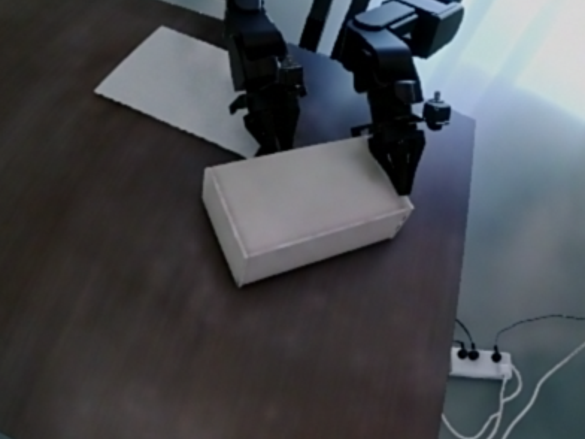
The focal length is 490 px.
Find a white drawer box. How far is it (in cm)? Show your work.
Position in the image: (354, 191)
Endpoints: (291, 149), (325, 258)
Apparent size = sqrt((325 - 291)^2 + (258 - 149)^2) = 114 px
Real size: about 15.4 cm
Depth = focal length * real size / apparent size = 490 * 15.4 / 114 = 66.2 cm
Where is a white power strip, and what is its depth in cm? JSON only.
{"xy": [482, 362], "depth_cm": 148.7}
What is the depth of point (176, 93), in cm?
73.5
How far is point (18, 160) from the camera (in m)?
0.58
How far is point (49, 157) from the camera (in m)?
0.60
